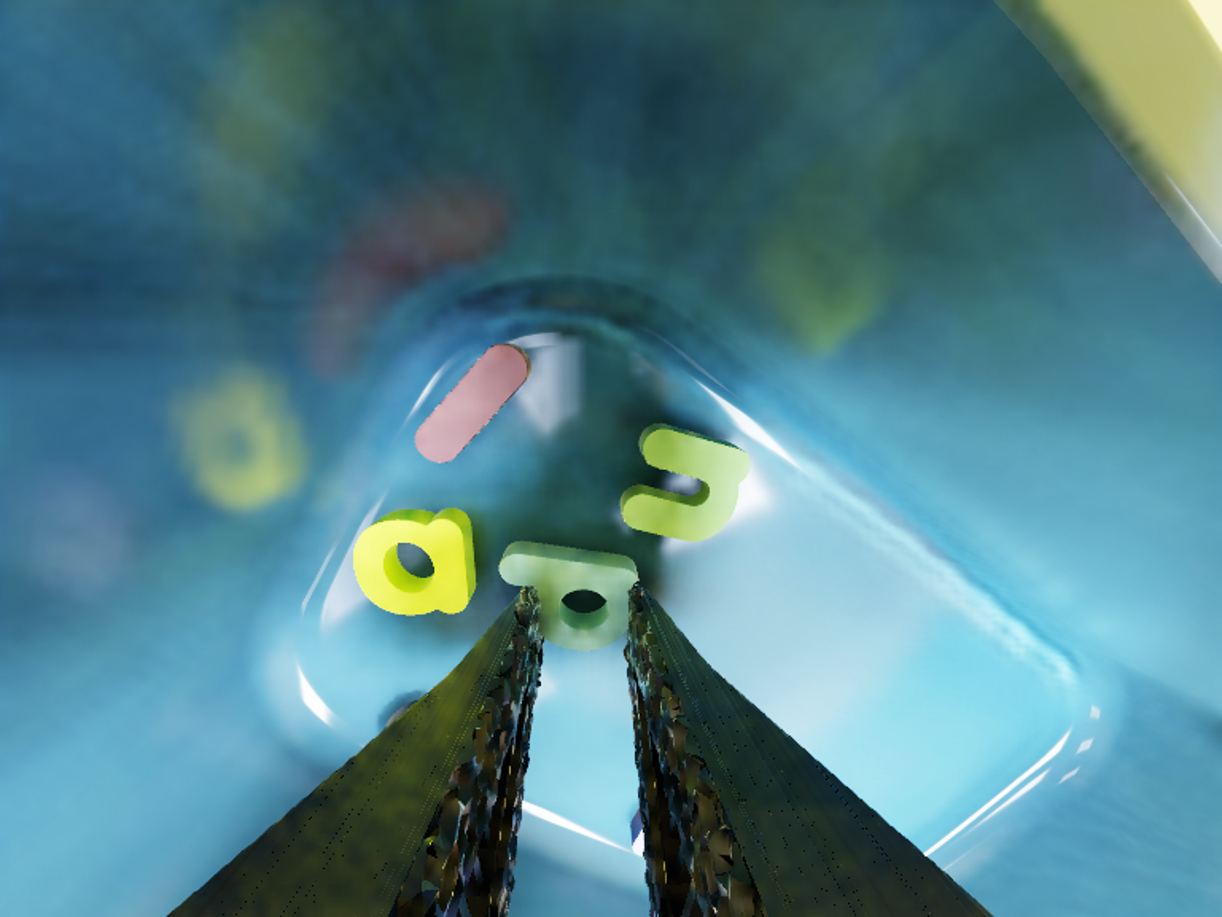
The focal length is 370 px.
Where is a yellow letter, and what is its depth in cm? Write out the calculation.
Location: (420, 529)
Endpoints: (412, 509), (415, 614)
Apparent size = sqrt((415 - 412)^2 + (614 - 509)^2) = 105 px
Physical size: about 2.5 cm
Depth = focal length * physical size / apparent size = 370 * 2.5 / 105 = 8.8 cm
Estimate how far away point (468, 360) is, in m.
0.08
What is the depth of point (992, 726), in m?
0.12
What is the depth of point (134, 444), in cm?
4.1
